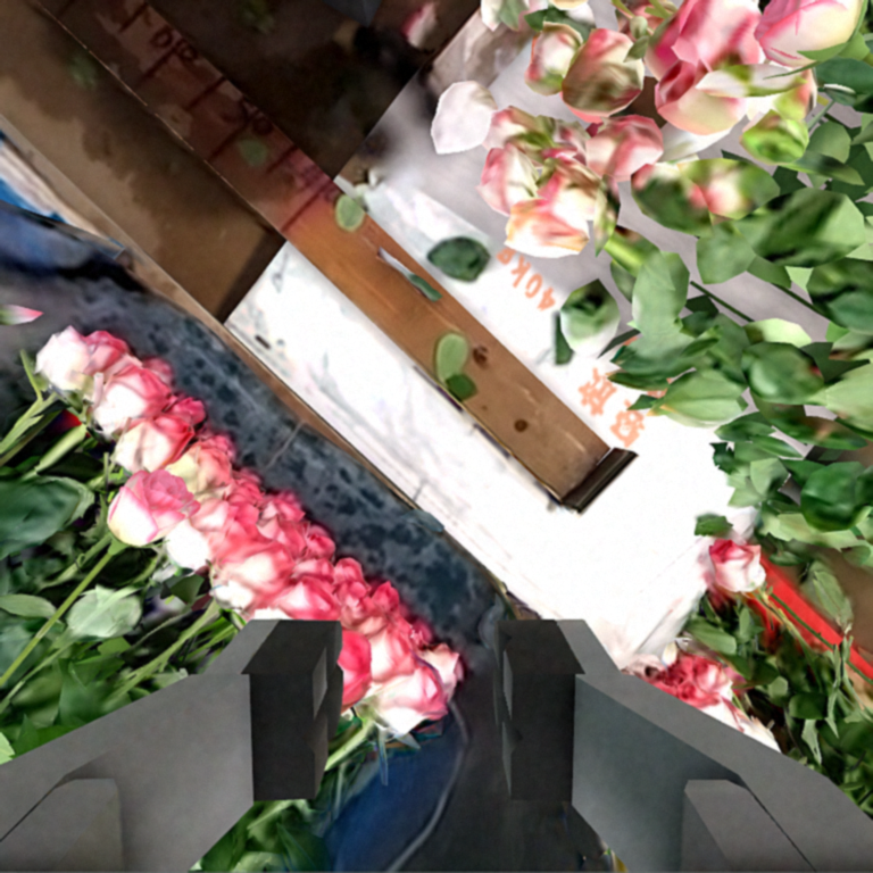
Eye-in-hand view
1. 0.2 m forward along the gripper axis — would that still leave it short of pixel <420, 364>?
Yep
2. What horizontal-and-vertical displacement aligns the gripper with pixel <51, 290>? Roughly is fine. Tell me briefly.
0.27 m left and 0.12 m up to line up with pixel <51, 290>.
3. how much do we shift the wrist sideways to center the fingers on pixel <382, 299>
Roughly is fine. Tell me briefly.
It comes to 0.05 m left.
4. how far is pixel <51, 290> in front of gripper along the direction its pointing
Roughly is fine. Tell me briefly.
Still 0.23 m.
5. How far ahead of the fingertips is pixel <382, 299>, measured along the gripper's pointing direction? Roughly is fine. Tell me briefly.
Estimated 0.37 m.
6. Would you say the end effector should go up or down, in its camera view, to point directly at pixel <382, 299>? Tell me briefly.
Up, toward pixel <382, 299>.
